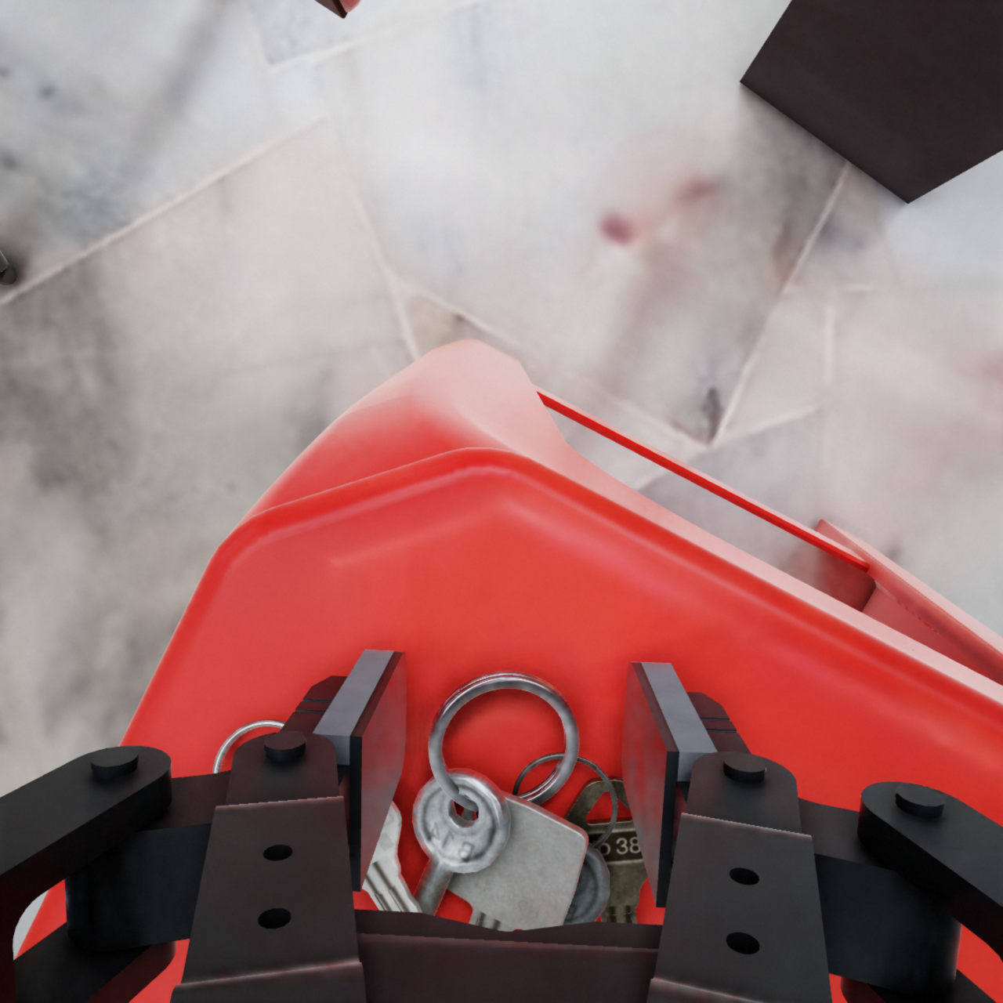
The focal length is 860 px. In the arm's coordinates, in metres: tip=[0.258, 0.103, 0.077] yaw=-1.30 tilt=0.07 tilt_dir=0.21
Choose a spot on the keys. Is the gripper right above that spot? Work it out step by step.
Keys: at (508, 875)
Where the gripper would land: (514, 691)
Error right in the picture ≈ 0.000 m
Error up in the picture ≈ -0.033 m
Picture right, in the arm's axes = (cos(yaw), sin(yaw)) = (cos(-1.30), sin(-1.30)) = (0.267, -0.964)
Picture up, in the arm's axes = (-sin(yaw), cos(yaw)) = (0.964, 0.267)
Move = error right * picture right + error up * picture up = 0.000 * (0.267, -0.964) + (-0.033) * (0.964, 0.267) = (-0.032, -0.009) m
Target = tip + move = (0.258, 0.103) + (-0.032, -0.009) = (0.226, 0.094) m
Distance to move = sqrt((-0.032)^2 + (-0.009)^2) = 0.033 m
Lined up (within 0.02 m)? 0.033 >= 0.02, so no
